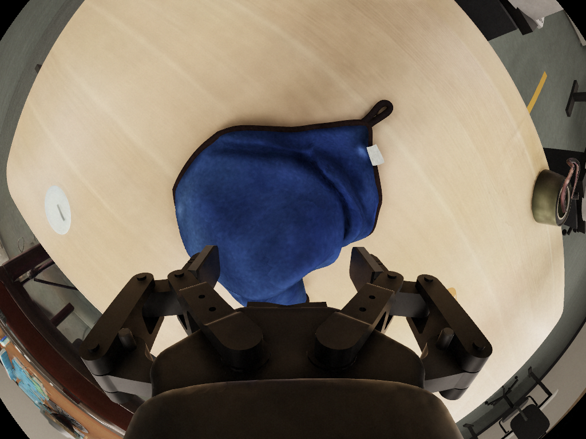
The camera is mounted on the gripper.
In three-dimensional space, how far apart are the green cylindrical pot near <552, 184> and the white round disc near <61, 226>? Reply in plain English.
The vector from the green cylindrical pot near <552, 184> to the white round disc near <61, 226> has a length of 29.2 inches.
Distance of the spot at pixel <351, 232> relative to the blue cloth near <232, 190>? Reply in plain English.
The Euclidean distance from the blue cloth near <232, 190> to the spot at pixel <351, 232> measures 4.1 inches.
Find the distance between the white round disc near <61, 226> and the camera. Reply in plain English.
Looking through the camera, the white round disc near <61, 226> is about 8.9 inches away.
